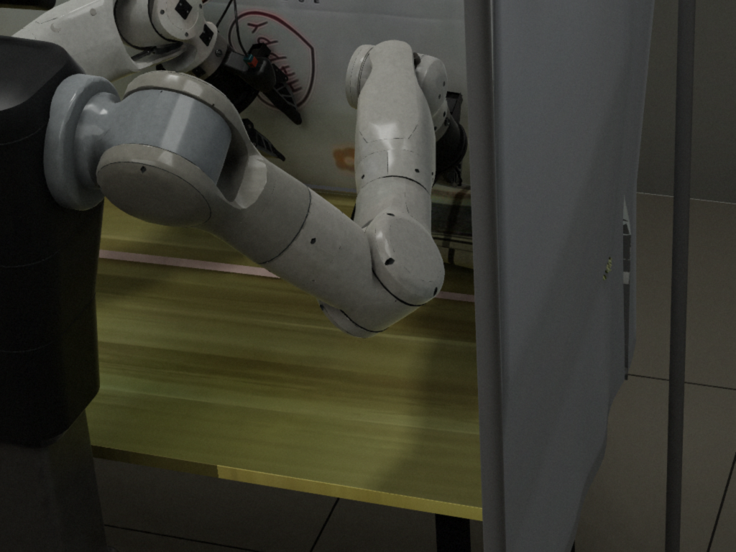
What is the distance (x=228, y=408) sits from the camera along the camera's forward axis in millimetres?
2464

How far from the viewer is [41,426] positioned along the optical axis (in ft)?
7.26

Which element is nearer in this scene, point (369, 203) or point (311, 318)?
point (369, 203)

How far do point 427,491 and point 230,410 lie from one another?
0.901ft

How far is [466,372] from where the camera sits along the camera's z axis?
2496 millimetres

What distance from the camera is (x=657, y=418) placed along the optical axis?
3.61 metres

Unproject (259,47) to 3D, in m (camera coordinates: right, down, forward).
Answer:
(-0.137, -0.288, 2.711)

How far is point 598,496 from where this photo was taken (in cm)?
345.2

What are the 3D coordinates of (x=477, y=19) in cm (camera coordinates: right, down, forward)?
(8.8, -20.6, 172.4)

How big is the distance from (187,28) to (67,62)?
496mm

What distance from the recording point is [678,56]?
107.90 inches

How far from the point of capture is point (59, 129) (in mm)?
2029

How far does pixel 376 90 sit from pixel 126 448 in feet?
1.61

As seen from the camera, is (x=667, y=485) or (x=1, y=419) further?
(x=667, y=485)

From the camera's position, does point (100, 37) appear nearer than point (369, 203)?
No

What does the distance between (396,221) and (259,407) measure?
0.37 metres

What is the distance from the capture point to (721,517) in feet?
11.13
